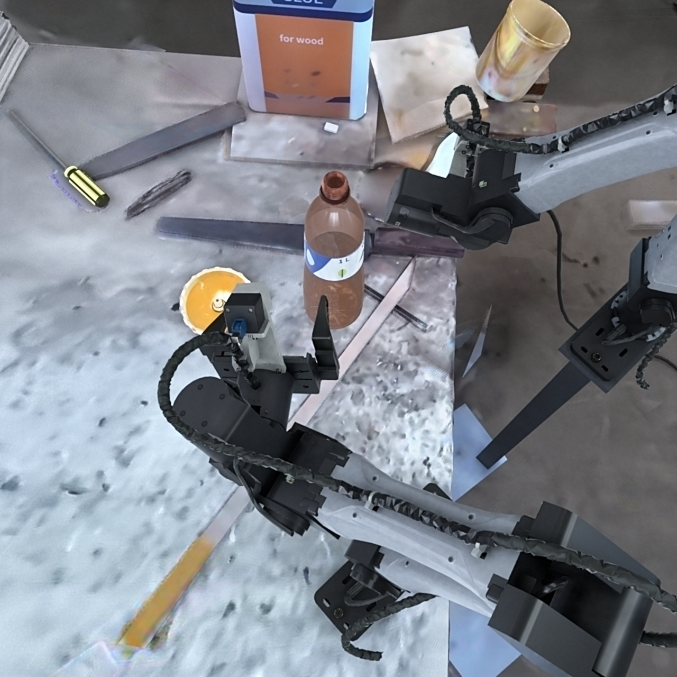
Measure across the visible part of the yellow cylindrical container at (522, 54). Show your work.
Real size ≈ 8.8 cm
Edge pixels: (491, 37), (545, 67)
Apparent size = √((545 − 491)² + (67 − 37)²) = 62 px
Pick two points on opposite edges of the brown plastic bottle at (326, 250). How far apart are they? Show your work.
Real size ≈ 6.8 cm
Edge pixels: (304, 250), (363, 250)
Apparent size = 363 − 304 = 59 px
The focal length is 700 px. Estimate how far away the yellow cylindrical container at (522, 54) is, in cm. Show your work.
Distance = focal length × real size ÷ apparent size = 700 × 8.8 ÷ 62 = 99.4 cm
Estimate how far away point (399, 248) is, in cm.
98.3
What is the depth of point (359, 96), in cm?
100.5
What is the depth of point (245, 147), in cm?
104.2
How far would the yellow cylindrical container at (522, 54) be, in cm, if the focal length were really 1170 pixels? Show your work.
Distance = focal length × real size ÷ apparent size = 1170 × 8.8 ÷ 62 = 166.1 cm
